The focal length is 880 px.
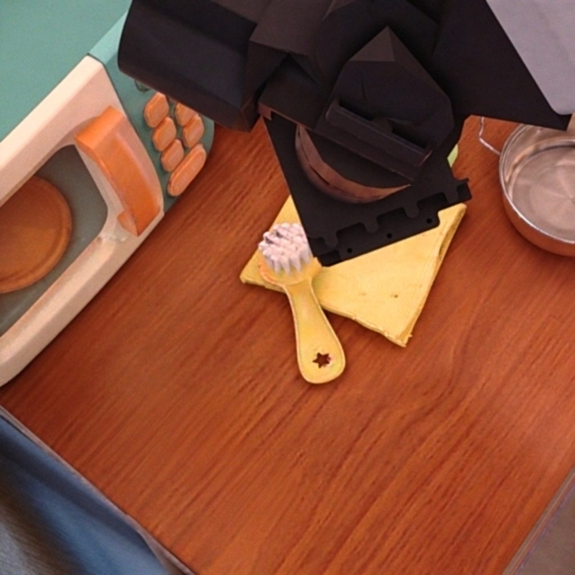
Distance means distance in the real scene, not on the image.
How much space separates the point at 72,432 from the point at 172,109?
19.9 cm

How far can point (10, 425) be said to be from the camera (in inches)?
31.60

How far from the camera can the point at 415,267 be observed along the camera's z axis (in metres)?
0.535

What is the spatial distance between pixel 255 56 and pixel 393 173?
6.2 centimetres

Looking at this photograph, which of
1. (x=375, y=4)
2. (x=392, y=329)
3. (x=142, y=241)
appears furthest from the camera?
(x=142, y=241)

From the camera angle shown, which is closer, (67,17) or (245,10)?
(245,10)

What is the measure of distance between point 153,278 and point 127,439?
105 mm

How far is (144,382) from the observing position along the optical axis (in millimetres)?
528

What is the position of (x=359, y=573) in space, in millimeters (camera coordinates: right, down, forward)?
(38, 153, 471)

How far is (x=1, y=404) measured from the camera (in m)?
0.530

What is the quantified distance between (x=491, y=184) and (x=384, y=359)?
139mm

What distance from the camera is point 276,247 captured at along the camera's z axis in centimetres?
52.0

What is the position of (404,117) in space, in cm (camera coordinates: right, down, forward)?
(3.3, -4.9, 25.1)

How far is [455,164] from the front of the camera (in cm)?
57.5

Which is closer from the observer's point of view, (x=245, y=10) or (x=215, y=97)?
(x=245, y=10)

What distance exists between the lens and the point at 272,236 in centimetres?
52.6

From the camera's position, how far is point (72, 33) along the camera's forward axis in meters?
0.449

